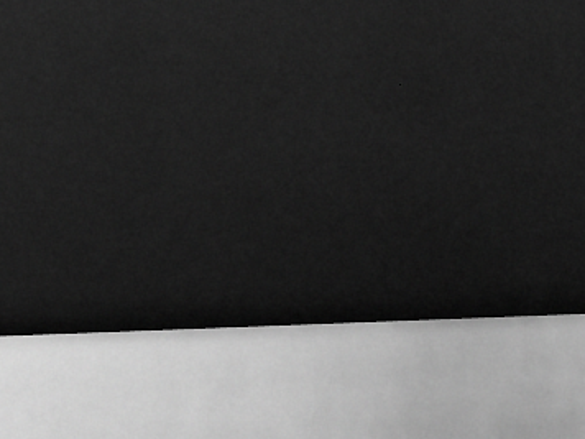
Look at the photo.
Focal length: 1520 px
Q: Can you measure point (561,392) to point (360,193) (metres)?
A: It comes to 0.046m.
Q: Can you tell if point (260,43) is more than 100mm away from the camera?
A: yes
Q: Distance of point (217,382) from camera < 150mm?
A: no
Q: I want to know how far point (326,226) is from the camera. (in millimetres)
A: Estimated at 235mm.
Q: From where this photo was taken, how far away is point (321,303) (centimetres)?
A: 22.9cm.
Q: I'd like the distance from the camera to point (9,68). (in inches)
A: 9.8in, roughly.
